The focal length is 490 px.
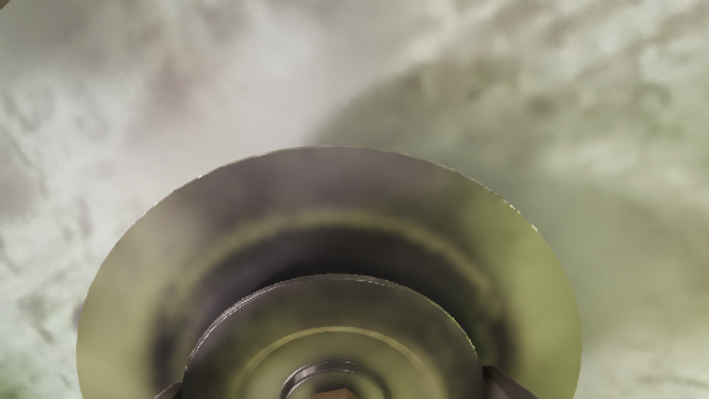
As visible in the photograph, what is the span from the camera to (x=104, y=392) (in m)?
0.108

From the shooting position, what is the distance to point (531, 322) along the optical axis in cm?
10.6

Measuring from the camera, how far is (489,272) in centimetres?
10.1

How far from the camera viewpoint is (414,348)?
0.098 metres

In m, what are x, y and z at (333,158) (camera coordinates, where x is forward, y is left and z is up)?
(0.090, 0.004, 0.007)

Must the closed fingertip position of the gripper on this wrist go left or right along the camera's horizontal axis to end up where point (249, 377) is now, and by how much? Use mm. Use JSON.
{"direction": "left", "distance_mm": 17}

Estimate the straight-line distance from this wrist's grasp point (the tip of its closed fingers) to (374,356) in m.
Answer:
0.017

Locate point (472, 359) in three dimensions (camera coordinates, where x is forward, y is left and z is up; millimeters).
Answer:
(101, -24, -33)

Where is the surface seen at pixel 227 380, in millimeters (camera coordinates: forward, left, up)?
(99, 25, -36)

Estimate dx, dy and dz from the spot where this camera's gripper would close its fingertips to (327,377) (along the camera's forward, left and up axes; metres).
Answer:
(-0.010, 0.001, 0.008)

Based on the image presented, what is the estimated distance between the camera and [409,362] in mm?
102

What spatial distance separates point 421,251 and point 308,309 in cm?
2.6

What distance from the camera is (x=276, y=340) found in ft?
0.315

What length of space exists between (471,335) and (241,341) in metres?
0.050

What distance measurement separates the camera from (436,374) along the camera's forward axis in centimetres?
10.1

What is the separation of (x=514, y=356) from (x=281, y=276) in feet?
0.180

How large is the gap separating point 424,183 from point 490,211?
1.5cm

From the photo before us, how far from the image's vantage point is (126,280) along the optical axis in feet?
0.322

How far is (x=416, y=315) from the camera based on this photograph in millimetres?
96
